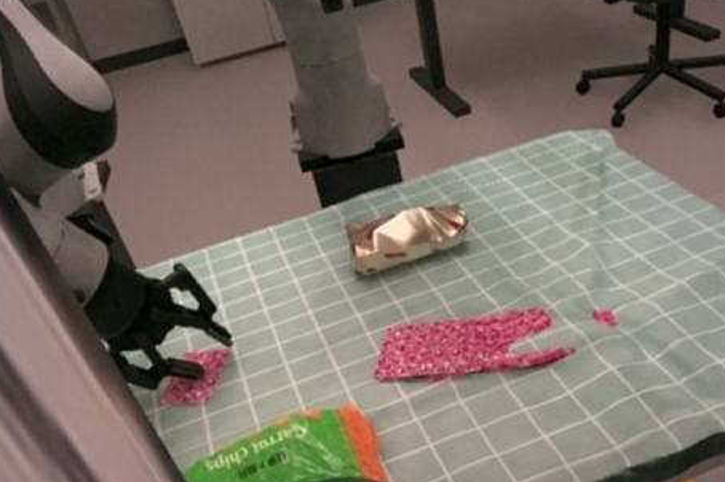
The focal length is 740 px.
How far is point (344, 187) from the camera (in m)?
1.204
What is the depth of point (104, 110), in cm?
63.2
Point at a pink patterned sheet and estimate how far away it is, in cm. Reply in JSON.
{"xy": [495, 339], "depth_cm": 78.1}
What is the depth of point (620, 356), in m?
0.736
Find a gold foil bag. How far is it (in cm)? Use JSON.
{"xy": [387, 241], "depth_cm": 90.0}
